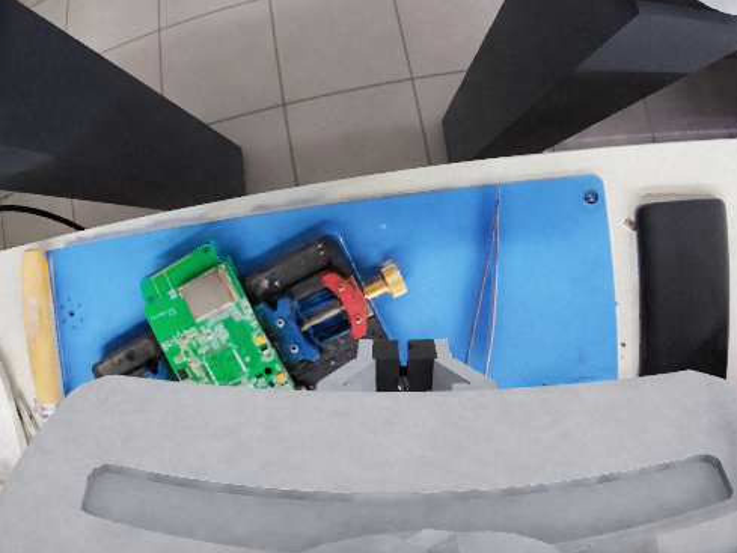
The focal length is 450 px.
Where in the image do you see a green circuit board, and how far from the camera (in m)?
(214,335), 0.210 m

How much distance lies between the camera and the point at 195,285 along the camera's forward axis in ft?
0.668

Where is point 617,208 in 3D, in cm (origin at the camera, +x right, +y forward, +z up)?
(13.8, 21.9, 3.7)

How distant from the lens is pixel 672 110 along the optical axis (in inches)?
39.02

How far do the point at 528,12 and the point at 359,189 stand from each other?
1.058ft

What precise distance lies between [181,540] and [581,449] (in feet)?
0.280

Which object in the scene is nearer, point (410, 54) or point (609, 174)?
point (609, 174)

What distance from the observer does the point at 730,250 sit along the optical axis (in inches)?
8.61

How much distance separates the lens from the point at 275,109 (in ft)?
3.274

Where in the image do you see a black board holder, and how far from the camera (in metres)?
(269, 287), 0.214 metres

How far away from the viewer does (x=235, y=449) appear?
0.305 ft

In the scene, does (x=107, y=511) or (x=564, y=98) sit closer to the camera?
(x=107, y=511)

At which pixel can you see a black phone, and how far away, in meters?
(685, 341), 0.217 meters

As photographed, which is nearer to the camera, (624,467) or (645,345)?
(624,467)

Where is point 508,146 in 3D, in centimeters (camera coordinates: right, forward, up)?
(22.8, 67.9, 21.0)

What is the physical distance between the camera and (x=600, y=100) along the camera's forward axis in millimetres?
420

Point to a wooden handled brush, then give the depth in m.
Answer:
(44,368), 0.213 m

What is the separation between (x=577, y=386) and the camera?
0.112m

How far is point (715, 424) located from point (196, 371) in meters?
0.215

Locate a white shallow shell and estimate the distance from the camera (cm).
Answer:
(0, 425), 23.1 cm

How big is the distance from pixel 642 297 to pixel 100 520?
0.258 metres

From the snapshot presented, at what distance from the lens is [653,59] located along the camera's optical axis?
11.42 inches
